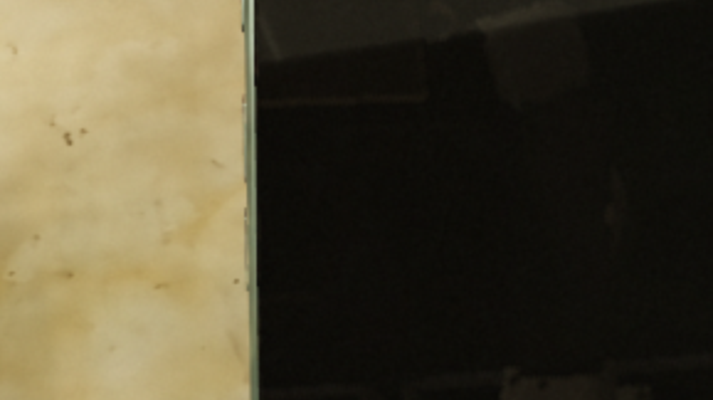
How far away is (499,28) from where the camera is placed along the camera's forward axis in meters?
0.127

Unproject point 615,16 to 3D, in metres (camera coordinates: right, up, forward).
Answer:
(0.029, 0.021, 0.127)

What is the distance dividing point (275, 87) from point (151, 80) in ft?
0.670

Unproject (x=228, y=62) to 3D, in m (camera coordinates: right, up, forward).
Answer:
(-0.037, 0.040, 0.330)

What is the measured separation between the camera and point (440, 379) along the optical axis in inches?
5.49

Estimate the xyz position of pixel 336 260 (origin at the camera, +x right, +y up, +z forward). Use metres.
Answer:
(-0.002, -0.007, 0.135)

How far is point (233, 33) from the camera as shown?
0.336 meters

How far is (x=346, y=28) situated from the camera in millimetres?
127

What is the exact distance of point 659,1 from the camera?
0.417ft

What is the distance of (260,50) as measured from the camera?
0.417 feet

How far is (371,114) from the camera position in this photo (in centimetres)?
13.0

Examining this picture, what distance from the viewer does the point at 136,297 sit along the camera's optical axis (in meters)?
0.284

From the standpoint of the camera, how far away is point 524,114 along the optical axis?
0.130 meters

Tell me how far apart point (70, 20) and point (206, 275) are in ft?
0.325
